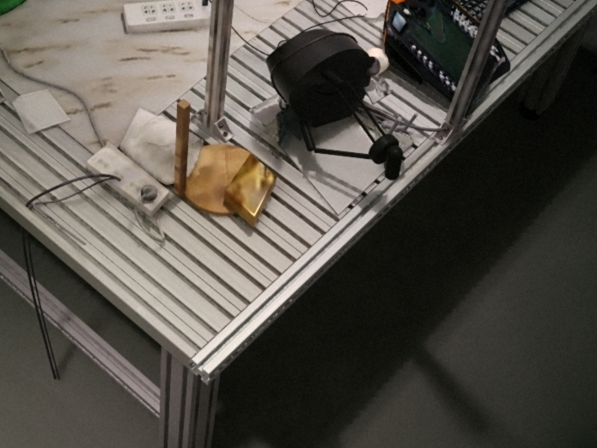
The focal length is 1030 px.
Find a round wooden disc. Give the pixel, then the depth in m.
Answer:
[198,185], 2.063 m

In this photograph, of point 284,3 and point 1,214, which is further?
point 1,214

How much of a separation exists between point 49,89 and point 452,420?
1311 millimetres

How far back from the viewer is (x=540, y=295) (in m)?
2.932

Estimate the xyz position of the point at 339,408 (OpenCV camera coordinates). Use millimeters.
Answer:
(106, 470, 2656)

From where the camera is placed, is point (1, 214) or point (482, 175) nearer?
point (1, 214)

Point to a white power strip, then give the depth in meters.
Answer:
[181, 7], 2.320 meters

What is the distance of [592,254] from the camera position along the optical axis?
3.037m

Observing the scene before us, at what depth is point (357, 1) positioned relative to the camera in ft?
8.002

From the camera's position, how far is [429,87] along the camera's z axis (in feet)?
7.593

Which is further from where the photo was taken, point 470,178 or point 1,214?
point 470,178

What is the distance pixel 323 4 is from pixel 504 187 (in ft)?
3.284

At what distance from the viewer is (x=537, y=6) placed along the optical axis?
2532 mm

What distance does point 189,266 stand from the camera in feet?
6.449

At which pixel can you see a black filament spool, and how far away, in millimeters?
(310, 136), 2091 millimeters

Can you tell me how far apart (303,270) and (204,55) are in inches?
22.82

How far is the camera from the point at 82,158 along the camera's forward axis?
6.835 feet

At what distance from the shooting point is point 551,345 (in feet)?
9.321

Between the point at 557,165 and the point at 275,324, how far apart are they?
107.6 cm

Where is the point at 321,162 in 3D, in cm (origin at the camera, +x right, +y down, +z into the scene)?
(4.8, -12.8, 214.2)

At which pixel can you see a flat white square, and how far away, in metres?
(36, 106), 2.137 metres
